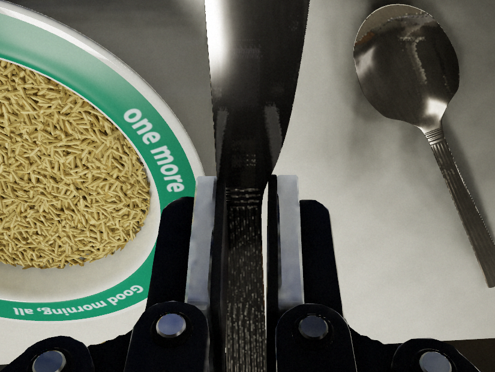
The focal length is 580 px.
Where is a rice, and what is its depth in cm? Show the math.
Location: (87, 222)
Edges: (64, 208), (126, 242)
Apparent span = sqrt((126 - 64)^2 + (242 - 208)^2) = 71 px
True span ≈ 3.1 cm
Distance = focal length * true span / apparent span = 580 * 3.1 / 71 = 25.3 cm
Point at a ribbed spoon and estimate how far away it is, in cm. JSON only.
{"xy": [413, 71], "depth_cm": 23.9}
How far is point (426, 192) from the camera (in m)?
0.28
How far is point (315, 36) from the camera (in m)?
0.23
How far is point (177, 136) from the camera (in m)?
0.21
